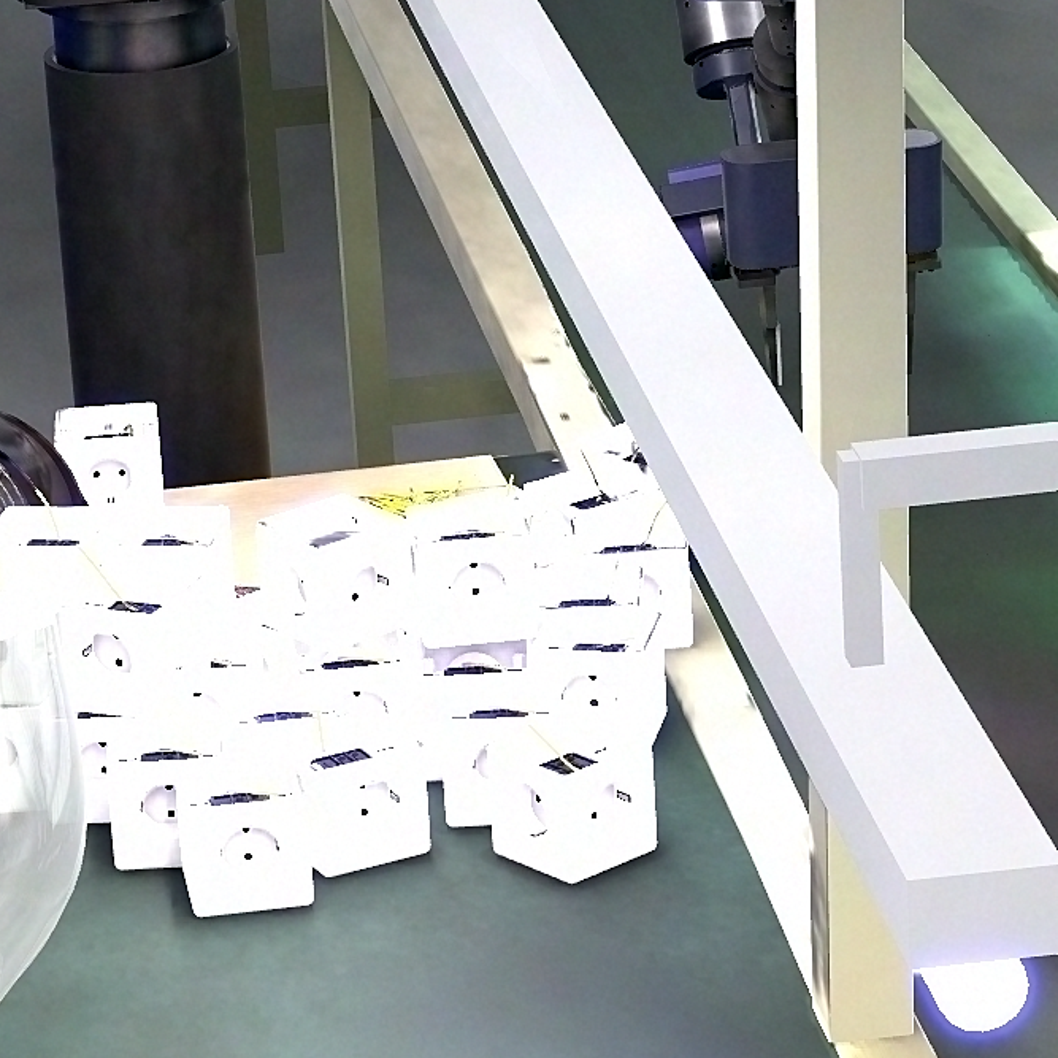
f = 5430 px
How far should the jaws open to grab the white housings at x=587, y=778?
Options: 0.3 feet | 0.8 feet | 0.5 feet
0.3 feet
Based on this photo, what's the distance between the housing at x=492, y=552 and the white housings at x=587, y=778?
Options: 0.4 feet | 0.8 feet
0.8 feet
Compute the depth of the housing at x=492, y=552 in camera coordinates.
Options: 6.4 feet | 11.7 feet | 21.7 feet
11.7 feet
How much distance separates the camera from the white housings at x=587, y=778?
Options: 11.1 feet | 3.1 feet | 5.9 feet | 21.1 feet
11.1 feet
